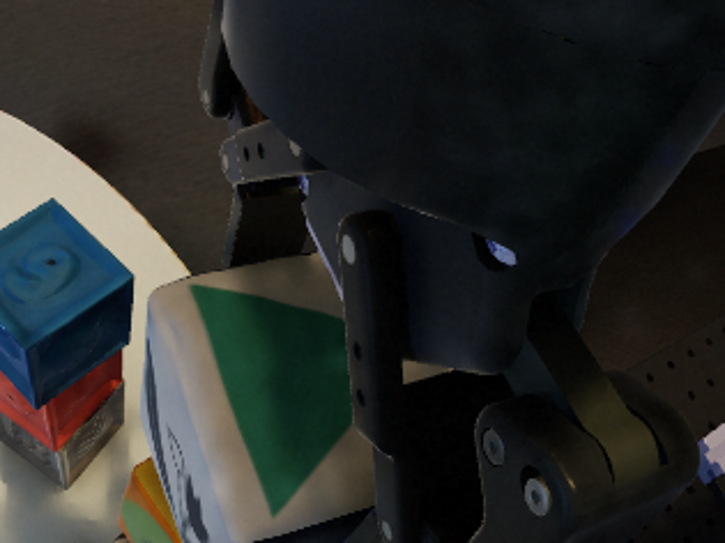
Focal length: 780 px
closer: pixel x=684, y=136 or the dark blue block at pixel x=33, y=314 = pixel x=684, y=136
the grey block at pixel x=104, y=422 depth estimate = 39.3cm
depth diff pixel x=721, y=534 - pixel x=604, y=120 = 36.2cm
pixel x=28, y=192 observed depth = 50.5cm
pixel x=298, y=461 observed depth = 17.9cm
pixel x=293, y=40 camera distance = 8.9cm
